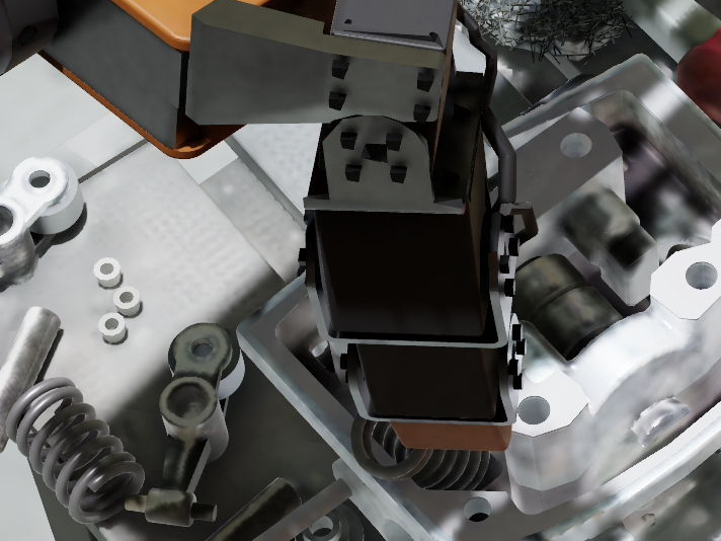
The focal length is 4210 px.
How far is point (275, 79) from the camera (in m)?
0.851
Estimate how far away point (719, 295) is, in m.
1.050
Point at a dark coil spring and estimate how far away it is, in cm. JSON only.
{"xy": [52, 454], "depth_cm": 112.9}
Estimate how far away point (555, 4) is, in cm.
120.4
